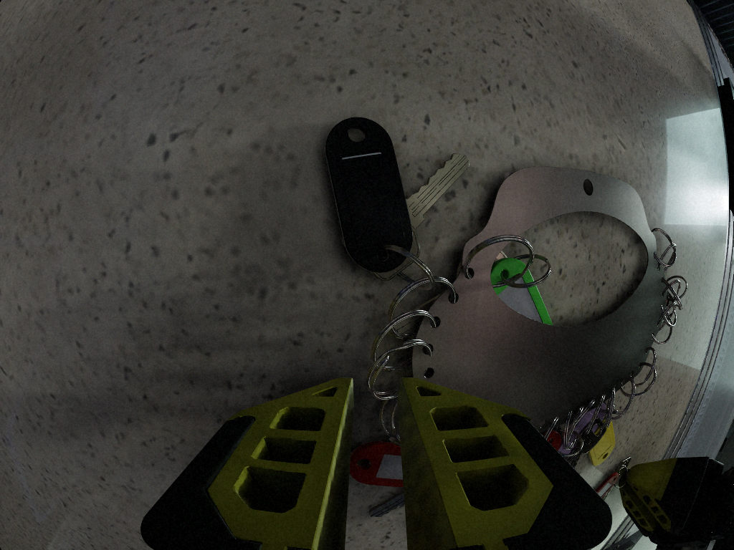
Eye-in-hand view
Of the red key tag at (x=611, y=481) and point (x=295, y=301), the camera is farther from the red key tag at (x=611, y=481).
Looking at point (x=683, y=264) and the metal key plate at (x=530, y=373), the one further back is point (x=683, y=264).
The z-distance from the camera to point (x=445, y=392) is 75 mm.
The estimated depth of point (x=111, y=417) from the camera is 89 mm.
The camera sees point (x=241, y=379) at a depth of 98 mm.
